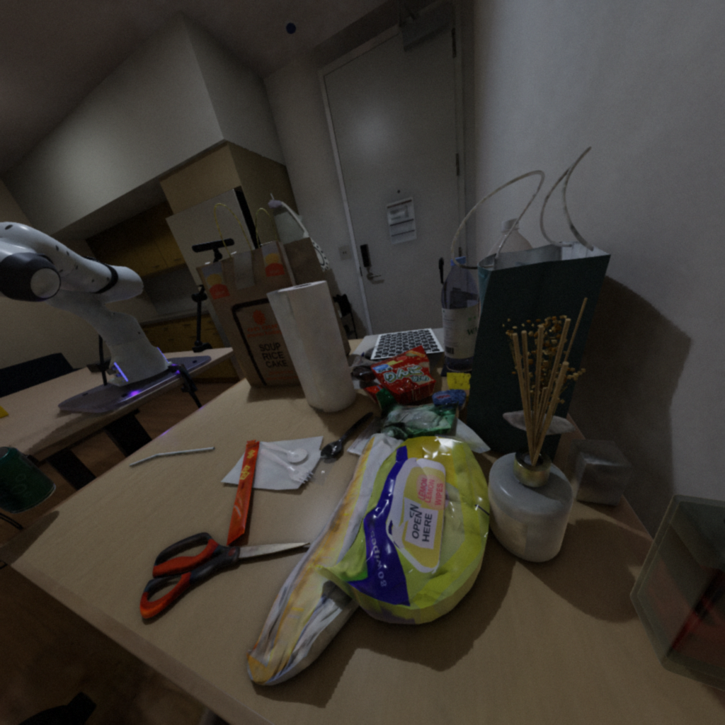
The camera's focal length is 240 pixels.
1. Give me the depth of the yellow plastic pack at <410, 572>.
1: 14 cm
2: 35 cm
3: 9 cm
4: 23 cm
4
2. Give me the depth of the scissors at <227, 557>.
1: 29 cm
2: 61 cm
1
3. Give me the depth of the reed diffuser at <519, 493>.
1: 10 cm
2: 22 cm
2
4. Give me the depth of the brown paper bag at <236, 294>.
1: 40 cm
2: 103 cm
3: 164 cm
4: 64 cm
4
